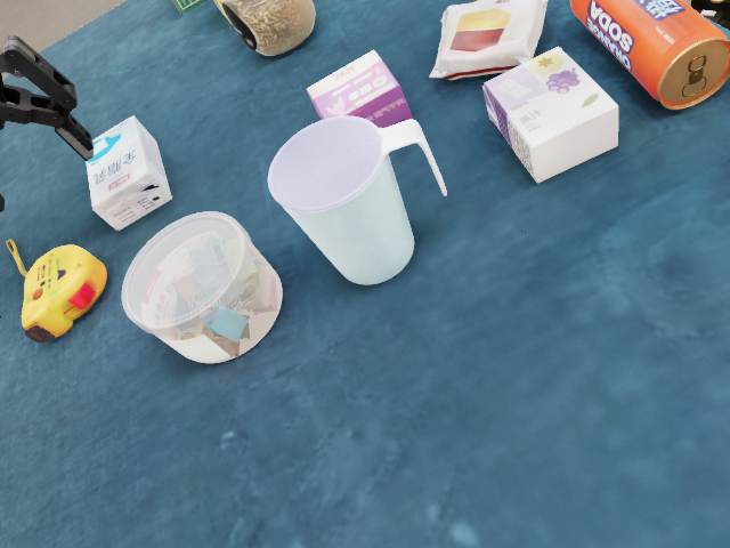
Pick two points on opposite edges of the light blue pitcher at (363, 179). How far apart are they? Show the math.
True span ≈ 10.9 cm
Edges: (313, 123), (413, 236)
Apparent span = √((413 − 313)² + (236 − 123)²) = 151 px
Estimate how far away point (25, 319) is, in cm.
50.0
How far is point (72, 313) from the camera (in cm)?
51.9
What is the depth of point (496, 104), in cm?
44.6
